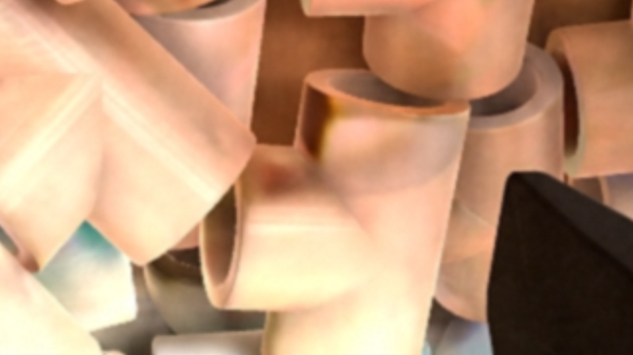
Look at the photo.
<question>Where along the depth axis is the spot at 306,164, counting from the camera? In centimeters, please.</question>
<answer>23.0 cm</answer>
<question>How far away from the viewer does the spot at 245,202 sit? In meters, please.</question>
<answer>0.220 m</answer>
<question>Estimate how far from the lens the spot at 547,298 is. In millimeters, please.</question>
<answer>82 mm</answer>
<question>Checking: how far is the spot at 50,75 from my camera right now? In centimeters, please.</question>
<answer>19.6 cm</answer>
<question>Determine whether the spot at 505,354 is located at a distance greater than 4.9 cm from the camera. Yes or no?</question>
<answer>yes</answer>
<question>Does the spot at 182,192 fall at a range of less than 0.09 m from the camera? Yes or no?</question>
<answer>no</answer>
